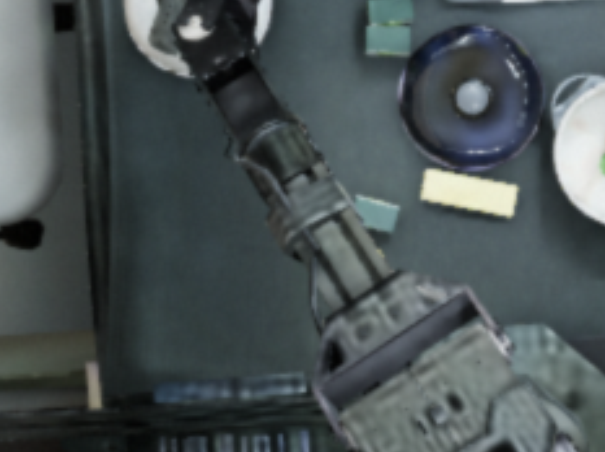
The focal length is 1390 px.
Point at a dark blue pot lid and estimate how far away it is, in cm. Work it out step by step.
Location: (492, 84)
Edges: (420, 149), (524, 45)
Size in pixels = √((524 − 420)² + (149 − 45)²) = 147 px
Physical size ≈ 12.0 cm
Depth = focal length × physical size ÷ size in pixels = 1390 × 12.0 ÷ 147 = 113.5 cm
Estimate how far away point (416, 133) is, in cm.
115.2
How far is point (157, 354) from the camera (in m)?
1.17
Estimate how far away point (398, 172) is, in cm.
116.2
